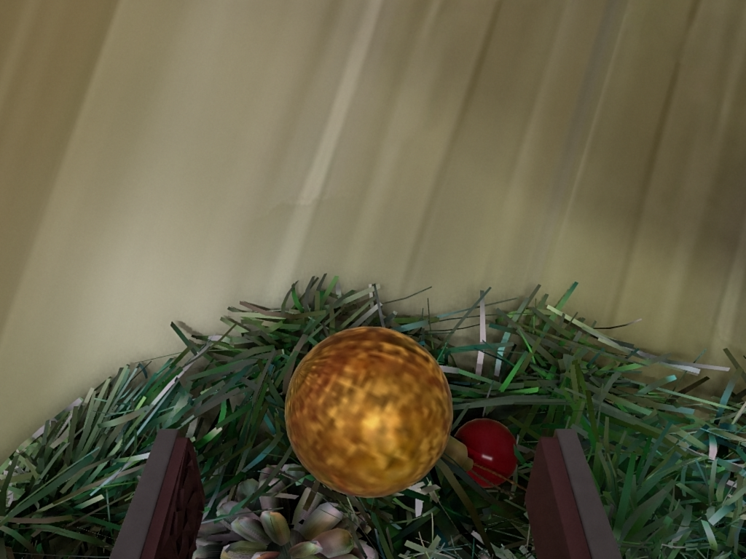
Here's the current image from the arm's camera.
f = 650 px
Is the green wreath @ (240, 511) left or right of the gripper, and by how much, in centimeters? 3.1 centimeters left
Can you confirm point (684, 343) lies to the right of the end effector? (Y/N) Y
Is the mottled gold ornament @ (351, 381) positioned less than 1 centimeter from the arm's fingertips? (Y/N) N
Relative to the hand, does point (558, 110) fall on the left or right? Right
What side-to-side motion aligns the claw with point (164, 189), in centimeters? 6.6 centimeters left
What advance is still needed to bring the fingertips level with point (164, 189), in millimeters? 109 millimeters
